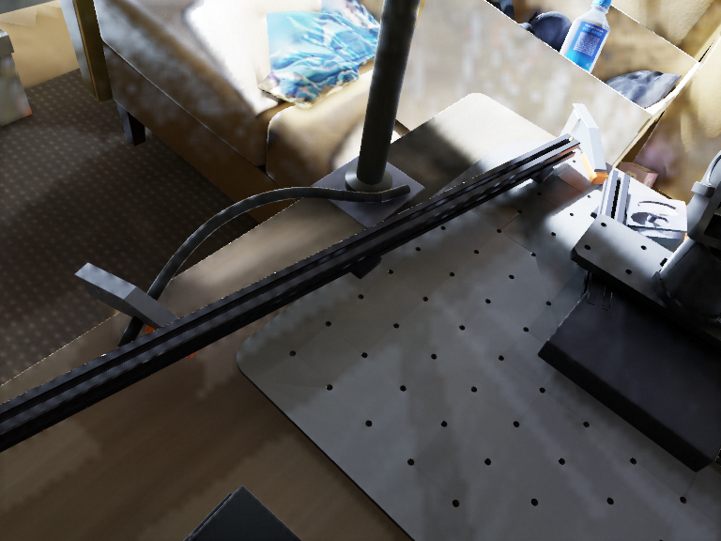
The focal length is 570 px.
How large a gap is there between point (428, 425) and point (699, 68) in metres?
0.945

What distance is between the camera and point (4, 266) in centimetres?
130.1

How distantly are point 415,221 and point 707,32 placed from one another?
84.8cm

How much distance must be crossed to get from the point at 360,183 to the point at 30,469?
0.357 meters

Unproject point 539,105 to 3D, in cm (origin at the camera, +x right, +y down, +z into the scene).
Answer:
(27.4, -25.2, 86.7)

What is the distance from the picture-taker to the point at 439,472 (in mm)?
396

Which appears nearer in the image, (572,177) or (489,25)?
(572,177)

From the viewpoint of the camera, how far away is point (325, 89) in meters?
1.118

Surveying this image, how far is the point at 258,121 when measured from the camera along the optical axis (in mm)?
1091

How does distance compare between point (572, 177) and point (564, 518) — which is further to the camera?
point (572, 177)

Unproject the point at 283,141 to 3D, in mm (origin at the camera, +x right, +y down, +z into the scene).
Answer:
(-145, -241, 1057)

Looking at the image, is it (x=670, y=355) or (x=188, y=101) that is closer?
(x=670, y=355)

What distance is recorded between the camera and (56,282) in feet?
4.246

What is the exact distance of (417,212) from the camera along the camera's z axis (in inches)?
20.21

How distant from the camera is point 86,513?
35.4cm

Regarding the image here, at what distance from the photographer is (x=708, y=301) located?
1.483ft

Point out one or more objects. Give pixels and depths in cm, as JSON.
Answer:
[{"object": "water bottle", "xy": [592, 37], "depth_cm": 99.3}, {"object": "blue patterned cloth", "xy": [327, 38], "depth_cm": 121.6}]

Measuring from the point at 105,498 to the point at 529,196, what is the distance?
0.467 metres
